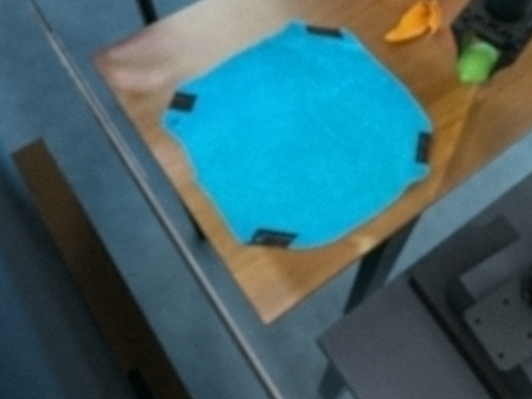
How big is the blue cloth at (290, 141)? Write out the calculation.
Actual size ≈ 31.5 cm
Endpoints: (206, 194), (394, 77)
Size in pixels = √((394 − 206)² + (194 − 77)²) = 221 px
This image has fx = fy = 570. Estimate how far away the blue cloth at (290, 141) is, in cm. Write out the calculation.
Depth = focal length × actual size / size in pixels = 570 × 31.5 / 221 = 81.2 cm
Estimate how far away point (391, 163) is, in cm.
77.0
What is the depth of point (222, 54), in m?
0.852
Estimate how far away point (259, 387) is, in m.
1.308
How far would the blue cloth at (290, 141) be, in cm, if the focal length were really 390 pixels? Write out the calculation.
Depth = focal length × actual size / size in pixels = 390 × 31.5 / 221 = 55.6 cm
